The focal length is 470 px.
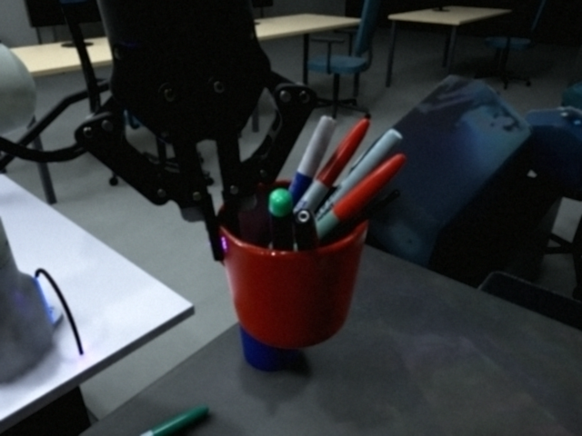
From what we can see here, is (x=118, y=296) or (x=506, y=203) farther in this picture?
(x=506, y=203)

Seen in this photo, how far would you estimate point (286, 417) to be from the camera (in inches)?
17.46

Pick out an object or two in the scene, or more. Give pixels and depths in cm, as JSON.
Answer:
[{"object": "red-capped marker", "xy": [343, 154], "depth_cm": 31.1}, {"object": "black rod", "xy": [380, 204], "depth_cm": 24.3}, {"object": "black marker", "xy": [306, 226], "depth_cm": 22.9}, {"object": "green-topped marker", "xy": [284, 226], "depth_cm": 23.5}, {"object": "white marker", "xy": [312, 160], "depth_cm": 31.0}]

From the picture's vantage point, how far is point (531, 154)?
1415 millimetres

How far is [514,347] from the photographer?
1.728 feet

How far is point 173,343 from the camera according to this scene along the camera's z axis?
1730 millimetres

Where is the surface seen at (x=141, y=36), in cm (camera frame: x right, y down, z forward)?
(-6.7, -8.1, 21.1)

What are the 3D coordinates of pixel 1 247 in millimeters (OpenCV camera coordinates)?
(-341, 35, 555)

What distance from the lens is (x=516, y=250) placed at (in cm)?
146.6

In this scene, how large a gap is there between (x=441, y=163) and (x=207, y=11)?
122.0 centimetres

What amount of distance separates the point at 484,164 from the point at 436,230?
0.783 ft

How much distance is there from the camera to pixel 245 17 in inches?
8.92

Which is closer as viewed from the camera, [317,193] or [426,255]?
[317,193]

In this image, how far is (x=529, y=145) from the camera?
1378 millimetres

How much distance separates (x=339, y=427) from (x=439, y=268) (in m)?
1.027

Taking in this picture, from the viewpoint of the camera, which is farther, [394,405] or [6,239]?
[6,239]

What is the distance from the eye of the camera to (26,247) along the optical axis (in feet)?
2.817

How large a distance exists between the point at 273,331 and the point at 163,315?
45.3cm
